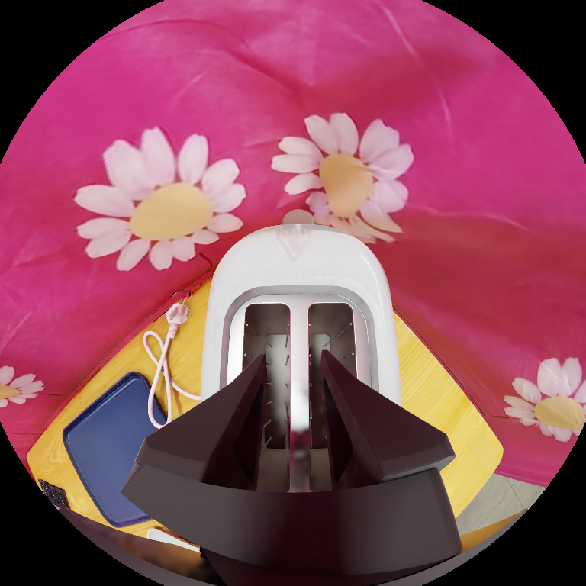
Camera distance of the toaster power cord at (151, 397), in millimeters? Format: JSON
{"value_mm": 226}
What depth does the camera see the spot at pixel (366, 350) at, in millimeters? Format: JSON
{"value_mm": 134}
What's the distance from my viewpoint to the spot at pixel (186, 510), in millimeters? Format: JSON
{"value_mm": 24}
Depth check: which is nearer the camera, the spot at pixel (288, 431) or the spot at pixel (294, 313)? Format: JSON
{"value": "spot at pixel (294, 313)"}
What is the depth value of the spot at pixel (252, 272), in millimeters? Format: JSON
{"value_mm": 142}
